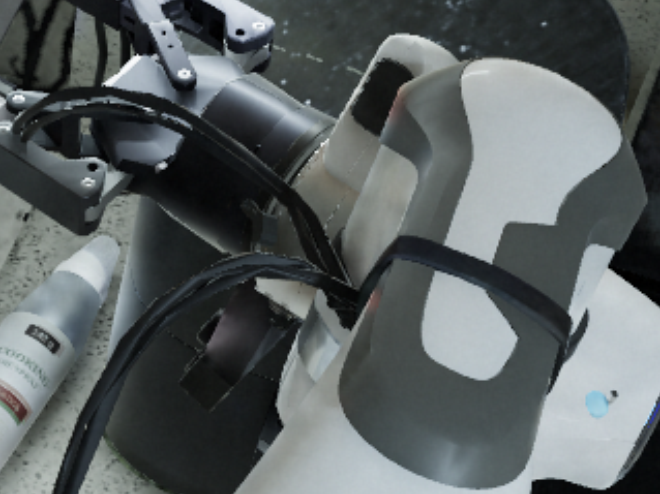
What's the difference between how far the white spray can @ <25, 371> is and how far the spot at pixel <290, 397> is from the camera?
A) 797 millimeters
B) 536 millimeters
C) 361 millimeters
B)
How much farther away does the spot at pixel <40, 439> sit than the spot at pixel <543, 100>?
A) 292 millimeters
B) 616 millimeters
C) 424 millimeters
D) 895 millimeters
B)
What's the depth to the spot at pixel <150, 27>?
A) 1895 millimeters
B) 1004 millimeters
B)
Could you work out the distance between the white spray can @ <25, 371> and the spot at pixel <205, 36>?
A) 410 millimeters
B) 608 millimeters
A)
What depth does the camera see the spot at pixel <598, 73> at?
A) 1276 millimeters
B) 2242 millimeters
A)
Determine whether the spot at pixel <205, 36> or the spot at pixel <98, 364> is closer to the camera.
A) the spot at pixel <205, 36>
B) the spot at pixel <98, 364>
A)
